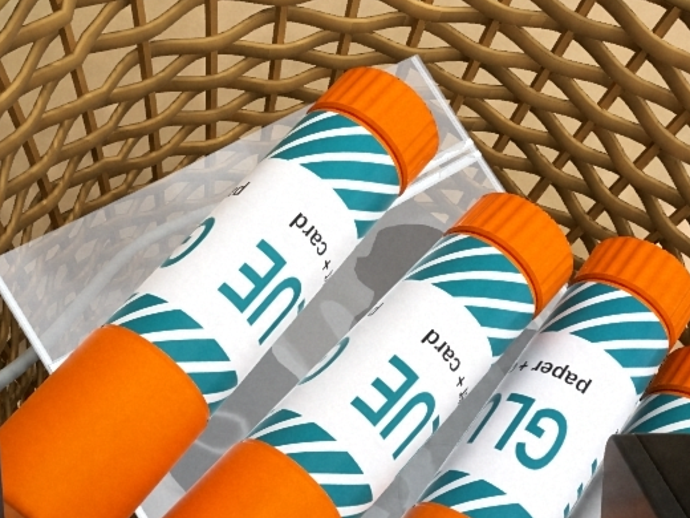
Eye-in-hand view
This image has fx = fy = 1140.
<question>What's the camera depth reading for the orange glue stick at column 370, row 136 in cm? Roughly is fine.</question>
<answer>about 17 centimeters</answer>
<question>Depth estimate for the point at column 11, row 39, please. Measure in cm. Roughly is fine.</question>
<answer>about 17 centimeters</answer>
<question>What is the depth value of the point at column 523, row 59 in cm? Roughly is fine.</question>
<answer>about 21 centimeters</answer>
<question>Let me check the distance from the point at column 523, row 59 to the orange glue stick at column 370, row 136. Measure in cm. Roughly is fine.</question>
<answer>about 6 centimeters</answer>
